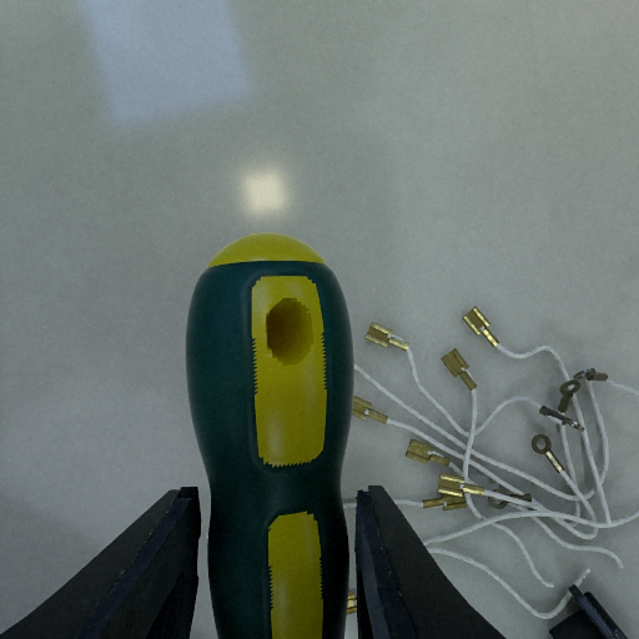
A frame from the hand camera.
> What distance separates the short white wire at pixel (426, 452) from the camera?
Approximately 7 in.
> Tell me the sideways offset of the short white wire at pixel (426, 452) relative to the end effector.
2 in to the right, roughly.
